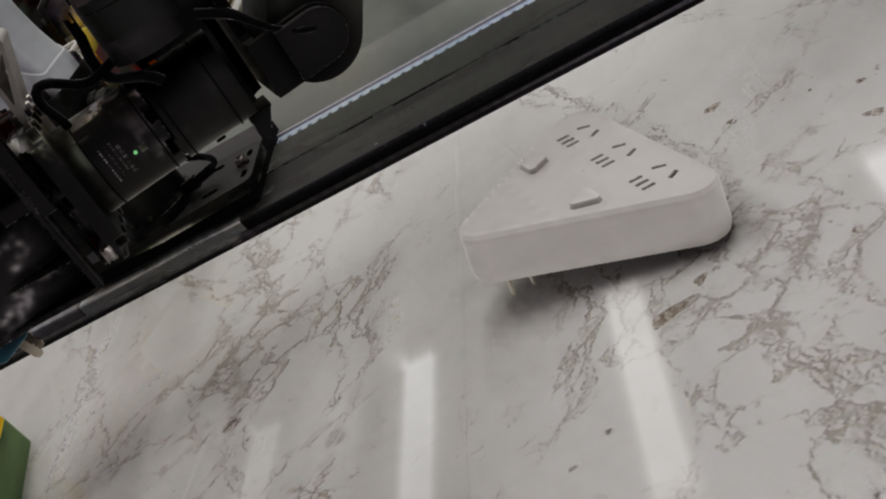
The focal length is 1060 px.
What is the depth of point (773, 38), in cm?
64.2
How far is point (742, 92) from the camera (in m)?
0.614
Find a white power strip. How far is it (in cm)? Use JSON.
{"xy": [599, 207], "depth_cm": 52.7}
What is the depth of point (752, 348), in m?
0.457
